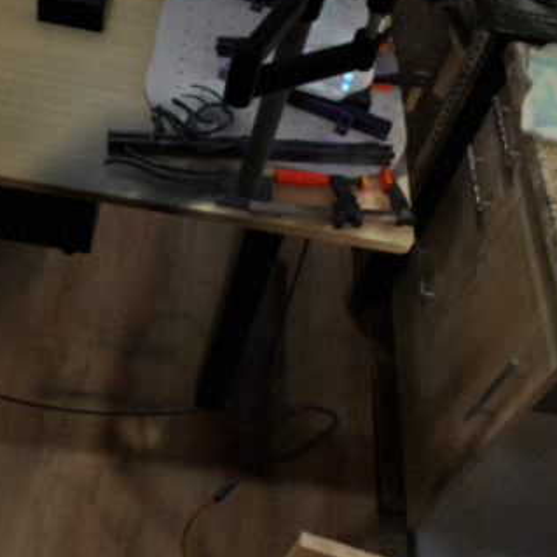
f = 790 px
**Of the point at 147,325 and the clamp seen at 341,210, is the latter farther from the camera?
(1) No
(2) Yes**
(1)

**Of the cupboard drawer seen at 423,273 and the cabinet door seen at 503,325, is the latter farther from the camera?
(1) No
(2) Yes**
(1)

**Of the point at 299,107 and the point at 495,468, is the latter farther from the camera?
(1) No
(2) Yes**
(2)

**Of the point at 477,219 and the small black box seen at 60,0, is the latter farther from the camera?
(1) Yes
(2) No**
(2)

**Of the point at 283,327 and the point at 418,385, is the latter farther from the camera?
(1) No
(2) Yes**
(1)

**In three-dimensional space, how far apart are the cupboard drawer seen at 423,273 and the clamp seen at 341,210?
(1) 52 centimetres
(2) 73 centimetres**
(2)

